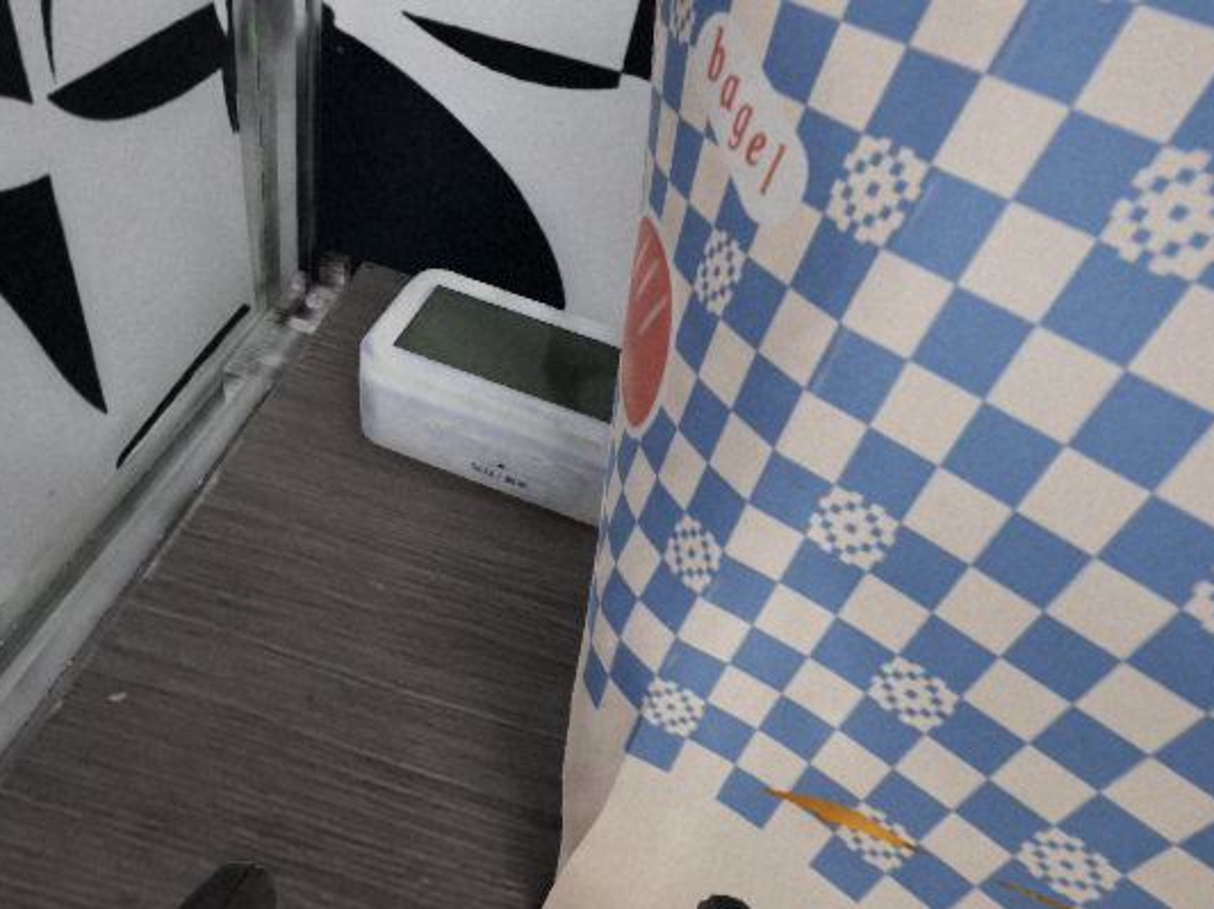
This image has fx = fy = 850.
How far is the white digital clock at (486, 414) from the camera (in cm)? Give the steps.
Actual span ~ 8.3 cm
Edge pixels: (464, 478), (527, 298)
Apparent span = sqrt((527 - 464)**2 + (478 - 298)**2) = 191 px
Depth = focal length * actual span / apparent span = 850 * 8.3 / 191 = 36.9 cm
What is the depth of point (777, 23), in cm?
13.0
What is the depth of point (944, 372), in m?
0.120
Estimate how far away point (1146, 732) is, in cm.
12.3
